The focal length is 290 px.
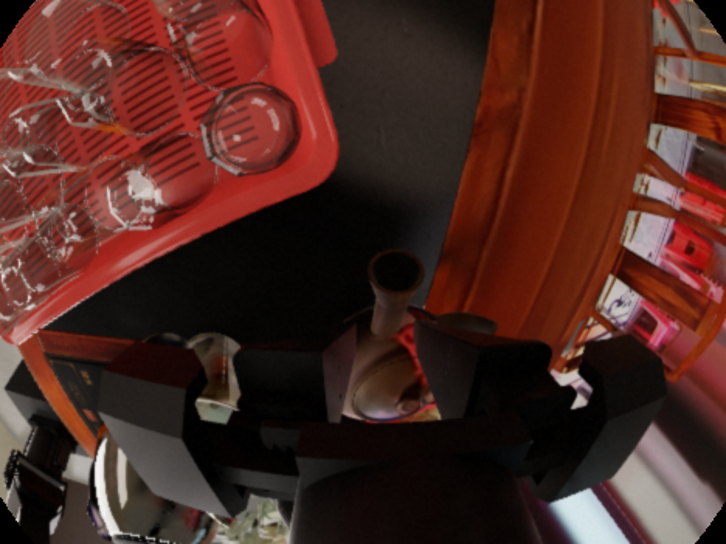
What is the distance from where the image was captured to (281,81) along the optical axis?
0.394 feet

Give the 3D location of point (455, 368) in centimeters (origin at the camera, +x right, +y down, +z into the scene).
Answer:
(3.3, 3.4, 9.7)

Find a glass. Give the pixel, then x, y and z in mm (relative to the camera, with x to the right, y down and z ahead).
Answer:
(238, 47), at (-44, -79, 76)

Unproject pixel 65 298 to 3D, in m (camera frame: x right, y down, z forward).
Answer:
(-0.185, 0.016, 0.116)

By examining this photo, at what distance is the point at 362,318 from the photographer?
0.214 m

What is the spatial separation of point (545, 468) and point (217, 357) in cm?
20.0

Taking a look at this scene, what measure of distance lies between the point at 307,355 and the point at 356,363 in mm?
128

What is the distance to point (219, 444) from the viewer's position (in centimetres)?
7.1

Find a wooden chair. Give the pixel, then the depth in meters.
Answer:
(647, 165), 0.479 meters

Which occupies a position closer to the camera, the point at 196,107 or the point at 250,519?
the point at 196,107

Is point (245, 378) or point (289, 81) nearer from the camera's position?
point (245, 378)

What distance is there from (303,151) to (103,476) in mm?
308

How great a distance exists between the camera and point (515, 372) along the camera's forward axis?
0.081 m

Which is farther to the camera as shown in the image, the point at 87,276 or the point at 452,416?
the point at 87,276

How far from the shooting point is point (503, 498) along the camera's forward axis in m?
0.039

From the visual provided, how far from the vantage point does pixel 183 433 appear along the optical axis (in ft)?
0.179

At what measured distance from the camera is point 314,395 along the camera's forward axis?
85 millimetres

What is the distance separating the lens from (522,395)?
0.217ft

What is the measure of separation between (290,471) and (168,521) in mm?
215
